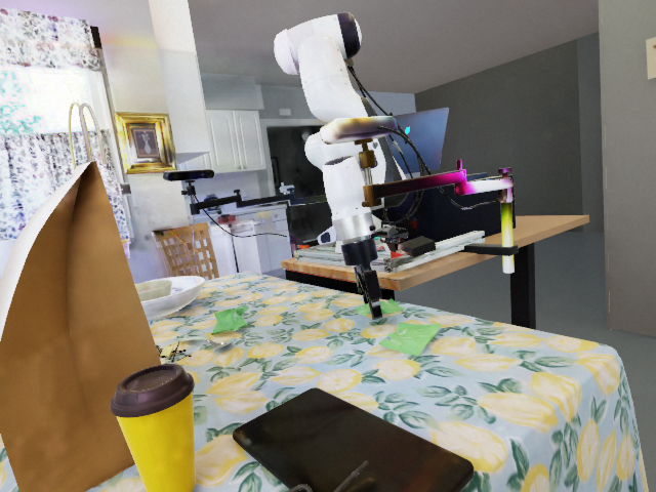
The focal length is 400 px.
What's the range from the camera to the surface at <130, 100>?
A: 200 centimeters B: 412 centimeters
A
The yellow cup at <166, 459> or the green packet at <409, 340>, which one's closer?
A: the green packet B: the yellow cup
B
Let me check the distance from the surface at <132, 79> to the surface at <567, 487>.
A: 229 centimeters B: 412 centimeters C: 1332 centimeters D: 741 centimeters
A
Tell me the distance from the camera to the chair at <186, 238>.
A: 214 centimeters B: 124 centimeters
A
Looking at this photo, is the surface at <372, 187> farther from the camera than the surface at <132, 79>?
A: Yes B: No
B
What's the camera depth reading for the surface at <533, 364>?
A: 62 centimeters B: 33 centimeters C: 18 centimeters
A
Tell me how far it is between the chair at <186, 238> and the green packet at <409, 340>.
A: 170 centimeters B: 300 centimeters
A
